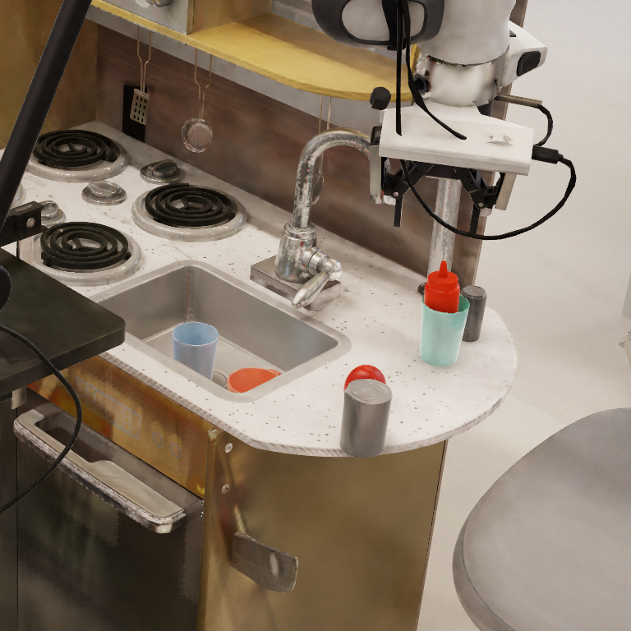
camera to the hanging round utensil at [195, 140] distance pls 6.1 ft
Distance of the teal cup at [435, 329] from the lens? 5.2 ft
Determine whether the hanging slotted spatula at [148, 97] or the larger gray cylinder at [369, 419] is closer to the camera. the larger gray cylinder
Point [122, 16] is less than 2.3 ft from camera, true? no
Checking: how far is the teal cup at [435, 329] from the hanging round utensil at [195, 140]? 1.5 ft
In this picture, how far from the camera is the tap lever at [321, 271]? 5.5 ft
Is point [335, 0] nearer the camera than the red squeeze bottle at [437, 294] is? yes
How big is the depth gap between point [578, 233] and point [24, 110]? 7.4 ft
